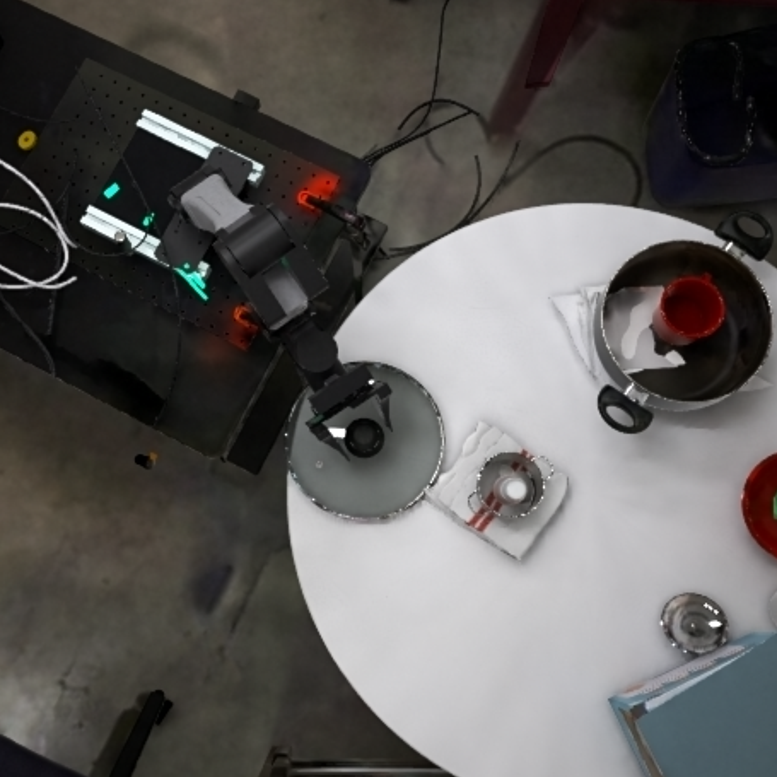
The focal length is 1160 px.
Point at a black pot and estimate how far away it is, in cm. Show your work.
Location: (677, 390)
Opposite edges: (654, 244), (718, 401)
Size in pixels = √((718 − 654)² + (401 − 244)²) = 170 px
True size ≈ 25.2 cm
Depth = focal length × true size ÷ size in pixels = 1160 × 25.2 ÷ 170 = 172.0 cm
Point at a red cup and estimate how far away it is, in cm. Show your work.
Location: (683, 320)
Opposite edges: (654, 326), (719, 293)
Size in pixels = √((719 − 654)² + (326 − 293)²) = 73 px
True size ≈ 10.6 cm
Depth = focal length × true size ÷ size in pixels = 1160 × 10.6 ÷ 73 = 168.4 cm
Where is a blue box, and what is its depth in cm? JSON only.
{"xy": [741, 764], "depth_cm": 148.9}
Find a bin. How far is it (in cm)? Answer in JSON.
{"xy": [747, 82], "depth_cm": 254.3}
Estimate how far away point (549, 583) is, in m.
1.718
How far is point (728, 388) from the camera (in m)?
1.732
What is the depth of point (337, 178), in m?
1.786
